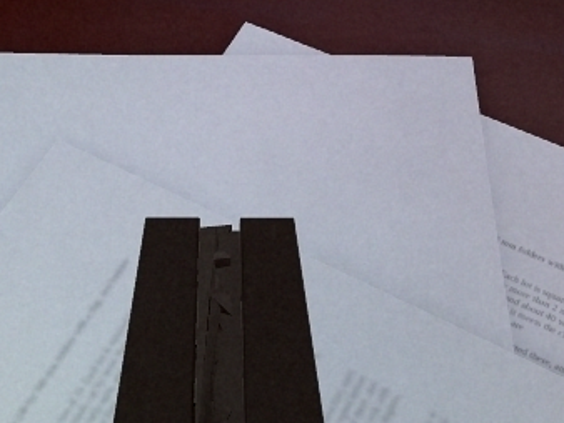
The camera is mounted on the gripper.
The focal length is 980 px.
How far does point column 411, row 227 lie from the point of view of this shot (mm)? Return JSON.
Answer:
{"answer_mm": 356}
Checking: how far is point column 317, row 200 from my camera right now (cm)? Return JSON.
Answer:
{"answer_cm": 36.0}
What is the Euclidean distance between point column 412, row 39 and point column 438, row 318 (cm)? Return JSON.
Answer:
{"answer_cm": 13.2}
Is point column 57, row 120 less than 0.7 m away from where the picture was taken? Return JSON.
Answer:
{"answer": true}
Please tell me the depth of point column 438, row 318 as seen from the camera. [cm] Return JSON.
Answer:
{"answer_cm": 33.5}
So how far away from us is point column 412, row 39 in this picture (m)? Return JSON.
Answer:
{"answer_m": 0.412}
